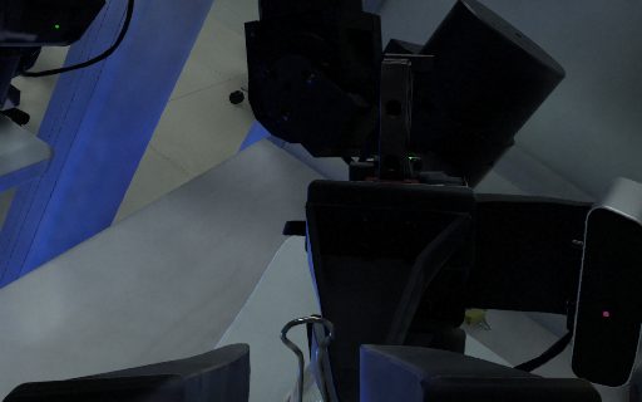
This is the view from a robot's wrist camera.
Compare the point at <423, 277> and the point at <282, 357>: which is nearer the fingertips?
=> the point at <423, 277>
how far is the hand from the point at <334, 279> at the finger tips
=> 6.1 centimetres
